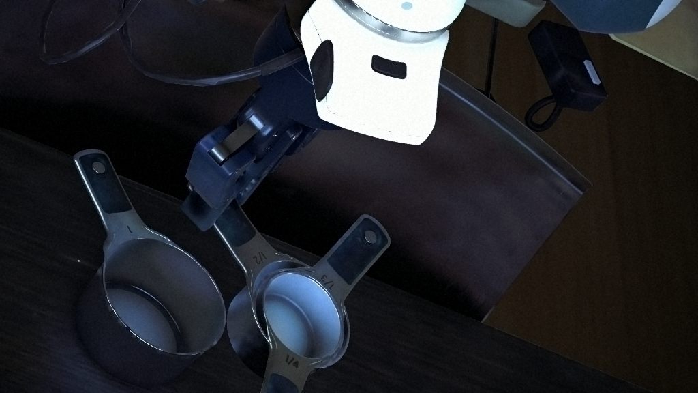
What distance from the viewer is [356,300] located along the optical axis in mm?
1808

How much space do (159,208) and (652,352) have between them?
154.4 cm

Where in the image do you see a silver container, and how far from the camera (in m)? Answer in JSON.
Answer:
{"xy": [157, 318], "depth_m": 1.693}

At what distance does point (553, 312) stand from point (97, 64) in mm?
1470

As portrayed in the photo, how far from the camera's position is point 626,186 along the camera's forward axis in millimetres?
3374

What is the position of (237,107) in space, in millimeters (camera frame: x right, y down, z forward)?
(-75, -60, 1807)

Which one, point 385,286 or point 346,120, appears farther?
point 385,286

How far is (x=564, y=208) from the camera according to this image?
5.995 feet

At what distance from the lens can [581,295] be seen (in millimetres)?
3197

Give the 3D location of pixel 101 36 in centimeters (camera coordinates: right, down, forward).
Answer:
(-13.2, -8.5, 142.9)

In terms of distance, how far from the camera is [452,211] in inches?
72.73

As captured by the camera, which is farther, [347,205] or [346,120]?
[347,205]

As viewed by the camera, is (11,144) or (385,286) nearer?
(11,144)

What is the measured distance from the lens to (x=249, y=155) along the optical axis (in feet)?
4.985

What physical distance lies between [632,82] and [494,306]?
1.679 metres

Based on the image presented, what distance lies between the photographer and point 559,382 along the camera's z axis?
187.4 cm

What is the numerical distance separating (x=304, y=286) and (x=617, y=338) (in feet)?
5.226

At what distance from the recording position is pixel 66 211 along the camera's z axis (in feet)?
5.598
